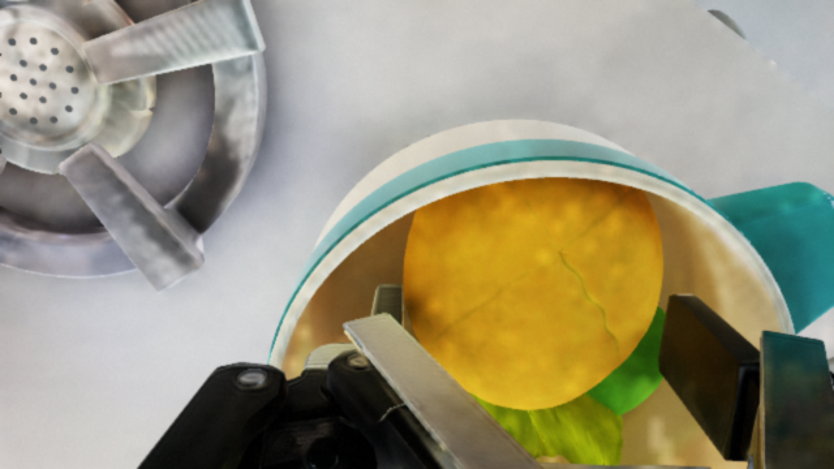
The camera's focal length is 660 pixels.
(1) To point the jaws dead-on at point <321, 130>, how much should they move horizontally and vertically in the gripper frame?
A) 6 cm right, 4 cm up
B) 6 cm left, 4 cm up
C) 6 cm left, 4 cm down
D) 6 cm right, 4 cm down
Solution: B) 6 cm left, 4 cm up
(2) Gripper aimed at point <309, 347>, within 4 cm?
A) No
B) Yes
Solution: A) No
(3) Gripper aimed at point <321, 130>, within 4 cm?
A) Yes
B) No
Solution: B) No
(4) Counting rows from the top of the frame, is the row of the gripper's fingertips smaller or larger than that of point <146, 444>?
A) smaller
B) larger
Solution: A) smaller
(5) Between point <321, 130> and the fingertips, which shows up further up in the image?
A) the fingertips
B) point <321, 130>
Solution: B) point <321, 130>
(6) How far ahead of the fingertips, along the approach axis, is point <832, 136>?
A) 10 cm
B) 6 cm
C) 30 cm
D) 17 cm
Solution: B) 6 cm
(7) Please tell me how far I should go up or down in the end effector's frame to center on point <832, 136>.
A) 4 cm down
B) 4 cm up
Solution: B) 4 cm up
